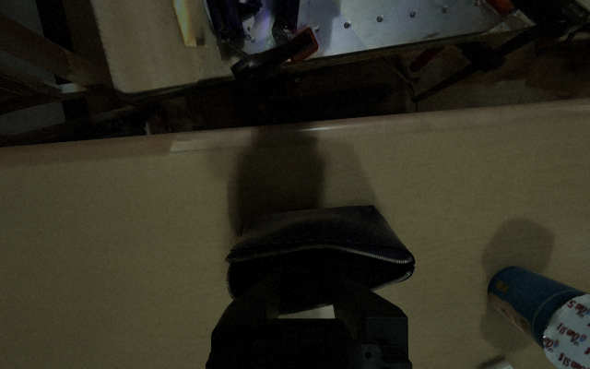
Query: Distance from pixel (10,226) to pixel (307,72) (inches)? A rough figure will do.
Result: That's roughly 18 in.
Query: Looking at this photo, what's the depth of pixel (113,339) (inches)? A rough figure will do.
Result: 12 in or so.
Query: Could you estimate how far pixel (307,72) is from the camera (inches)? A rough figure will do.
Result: Around 14 in.
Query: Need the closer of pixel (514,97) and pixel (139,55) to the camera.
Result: Pretty sure it's pixel (139,55).
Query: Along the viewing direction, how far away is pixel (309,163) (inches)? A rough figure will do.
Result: Estimated at 11 in.
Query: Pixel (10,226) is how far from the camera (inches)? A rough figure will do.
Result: About 11 in from the camera.
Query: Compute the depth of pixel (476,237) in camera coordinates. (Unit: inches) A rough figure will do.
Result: Roughly 12 in.
